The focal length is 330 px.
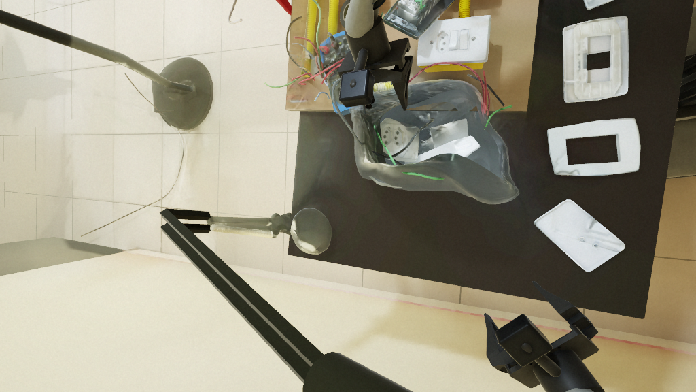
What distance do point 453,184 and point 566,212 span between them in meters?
0.23

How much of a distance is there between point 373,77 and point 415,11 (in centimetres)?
16.0

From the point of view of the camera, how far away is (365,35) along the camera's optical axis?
0.45 m

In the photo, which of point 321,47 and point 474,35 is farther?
point 321,47

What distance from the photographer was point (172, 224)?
1.525 ft

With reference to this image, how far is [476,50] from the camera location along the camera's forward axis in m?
0.52

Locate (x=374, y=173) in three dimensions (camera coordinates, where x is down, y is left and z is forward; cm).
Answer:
(-3.6, -4.2, 52.9)

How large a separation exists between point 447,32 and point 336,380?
52.4cm

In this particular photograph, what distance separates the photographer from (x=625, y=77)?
50.0cm

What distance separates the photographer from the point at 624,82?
0.50m

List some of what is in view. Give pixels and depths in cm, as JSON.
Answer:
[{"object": "white open frame plate", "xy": [624, 131], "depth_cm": 50.0}, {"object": "white switch plate", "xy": [431, 40], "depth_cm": 54.2}, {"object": "white blank plate", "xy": [595, 250], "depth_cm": 52.4}]

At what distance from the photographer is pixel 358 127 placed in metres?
0.52

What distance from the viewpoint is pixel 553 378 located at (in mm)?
386

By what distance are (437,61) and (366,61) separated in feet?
0.46

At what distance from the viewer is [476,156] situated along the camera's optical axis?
584 millimetres

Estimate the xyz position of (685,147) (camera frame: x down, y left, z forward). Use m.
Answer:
(-0.137, -0.952, 0.925)

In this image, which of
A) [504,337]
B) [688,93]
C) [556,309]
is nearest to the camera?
[504,337]

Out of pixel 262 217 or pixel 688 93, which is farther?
pixel 262 217
